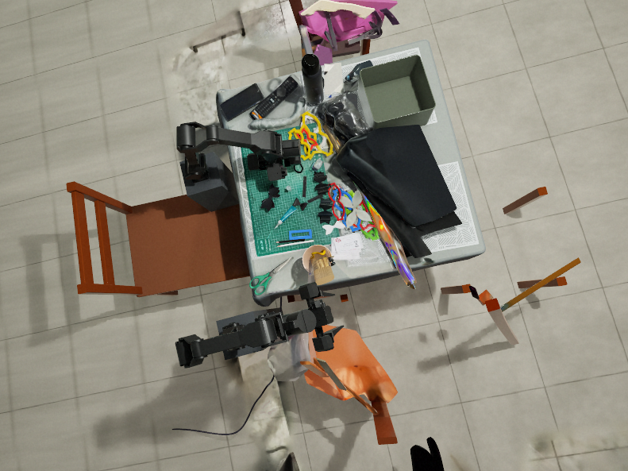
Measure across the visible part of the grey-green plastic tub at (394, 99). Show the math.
True size: about 24.1 cm
Edge pixels: (361, 105), (430, 87)
Apparent size = sqrt((430 - 361)^2 + (105 - 87)^2) = 71 px
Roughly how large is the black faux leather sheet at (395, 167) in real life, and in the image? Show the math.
True size: about 40.8 cm
Edge pixels: (369, 131), (440, 229)
Apparent size = sqrt((440 - 369)^2 + (229 - 131)^2) = 121 px
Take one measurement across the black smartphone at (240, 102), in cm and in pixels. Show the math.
True size: about 16.7 cm
Edge pixels: (223, 113), (261, 91)
Apparent size = sqrt((261 - 223)^2 + (113 - 91)^2) = 44 px
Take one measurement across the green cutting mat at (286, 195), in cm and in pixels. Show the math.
True size: about 25.7 cm
Edge pixels: (248, 202), (317, 191)
Apparent size = sqrt((317 - 248)^2 + (202 - 191)^2) = 70 px
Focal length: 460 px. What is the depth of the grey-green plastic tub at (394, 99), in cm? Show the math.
Distance = focal length * true size / apparent size = 460 * 24.1 / 71 = 156.1 cm
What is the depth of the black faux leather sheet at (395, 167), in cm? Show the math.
Distance = focal length * true size / apparent size = 460 * 40.8 / 121 = 155.1 cm
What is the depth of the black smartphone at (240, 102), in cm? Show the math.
Distance = focal length * true size / apparent size = 460 * 16.7 / 44 = 174.6 cm
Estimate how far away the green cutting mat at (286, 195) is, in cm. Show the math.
Distance = focal length * true size / apparent size = 460 * 25.7 / 70 = 168.9 cm
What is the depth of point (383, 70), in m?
1.625
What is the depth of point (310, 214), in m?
1.673
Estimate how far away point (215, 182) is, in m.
1.751
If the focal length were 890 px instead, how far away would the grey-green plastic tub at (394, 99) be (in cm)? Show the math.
Distance = focal length * true size / apparent size = 890 * 24.1 / 71 = 302.1 cm
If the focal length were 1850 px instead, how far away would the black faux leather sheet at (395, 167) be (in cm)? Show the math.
Distance = focal length * true size / apparent size = 1850 * 40.8 / 121 = 623.8 cm
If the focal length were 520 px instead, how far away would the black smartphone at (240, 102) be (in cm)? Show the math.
Distance = focal length * true size / apparent size = 520 * 16.7 / 44 = 197.4 cm
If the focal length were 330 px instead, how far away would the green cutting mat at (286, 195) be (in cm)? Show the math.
Distance = focal length * true size / apparent size = 330 * 25.7 / 70 = 121.2 cm
